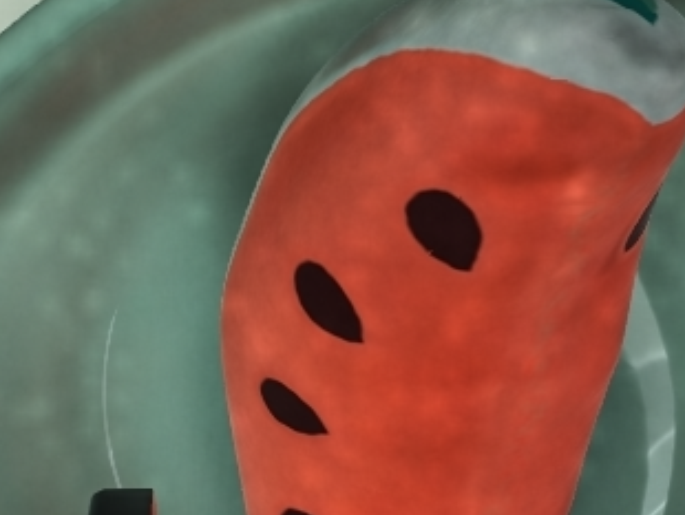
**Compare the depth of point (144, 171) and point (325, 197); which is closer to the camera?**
point (325, 197)

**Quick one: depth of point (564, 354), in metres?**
0.185 m

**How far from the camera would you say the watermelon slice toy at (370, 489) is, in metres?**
0.196 m

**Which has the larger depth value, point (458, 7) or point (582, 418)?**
point (582, 418)

